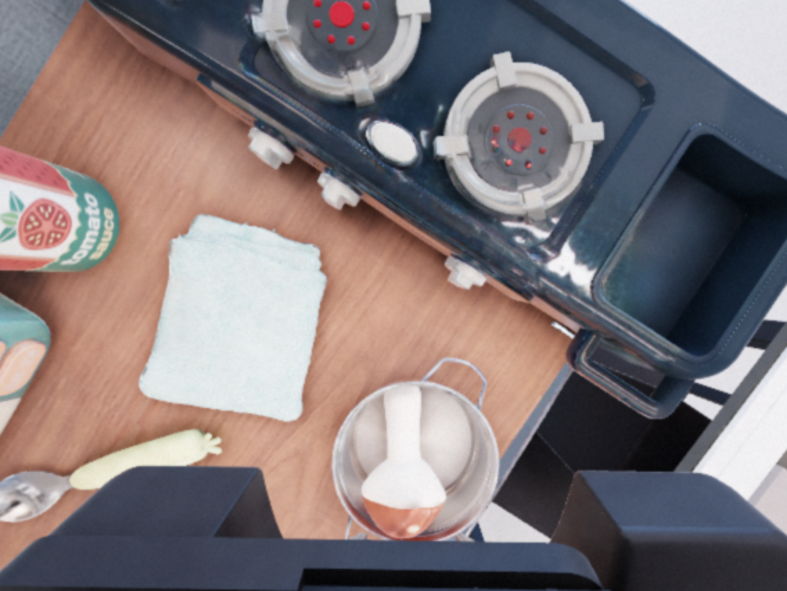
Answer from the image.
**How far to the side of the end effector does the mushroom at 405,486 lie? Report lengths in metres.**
Close to 0.003 metres to the left.

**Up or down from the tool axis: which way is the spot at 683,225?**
To aim directly at the spot at 683,225, the end effector must shift, in its own frame, up.

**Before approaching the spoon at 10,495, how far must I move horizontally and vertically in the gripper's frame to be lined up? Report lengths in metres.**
To line the gripper up with the spoon at 10,495 in its own frame, it should move 0.264 metres to the left and 0.056 metres down.

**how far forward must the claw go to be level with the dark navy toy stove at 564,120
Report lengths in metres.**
Something like 0.096 metres.

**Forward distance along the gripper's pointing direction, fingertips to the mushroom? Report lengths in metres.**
About 0.052 metres along the axis.

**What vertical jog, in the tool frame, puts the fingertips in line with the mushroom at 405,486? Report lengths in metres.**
In the gripper frame, the vertical correction needed to align with the mushroom at 405,486 is 0.022 metres down.

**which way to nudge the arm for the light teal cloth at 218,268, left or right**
Left, as far as I can tell.

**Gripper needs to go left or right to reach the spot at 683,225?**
Should be right.

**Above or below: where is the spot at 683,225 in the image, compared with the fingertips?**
In the image, the spot at 683,225 is above the fingertips.

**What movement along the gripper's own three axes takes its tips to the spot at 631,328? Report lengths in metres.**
To get to the spot at 631,328: 0.121 metres to the right, 0.064 metres up and 0.074 metres forward.

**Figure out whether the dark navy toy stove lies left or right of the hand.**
From what I can see, right.

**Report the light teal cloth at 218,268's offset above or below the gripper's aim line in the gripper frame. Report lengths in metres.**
For the arm to point straight at the light teal cloth at 218,268, its up/down shift in the gripper frame is 0.091 metres up.

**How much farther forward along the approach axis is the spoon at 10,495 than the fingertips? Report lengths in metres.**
That'd be 0.078 metres.

